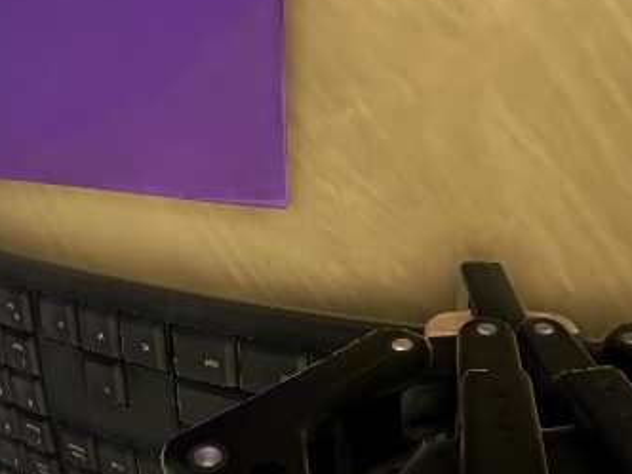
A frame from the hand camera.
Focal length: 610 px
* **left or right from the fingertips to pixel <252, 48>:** left
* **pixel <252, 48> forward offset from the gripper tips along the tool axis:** 1.8 cm
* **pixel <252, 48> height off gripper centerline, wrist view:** up: 6.7 cm
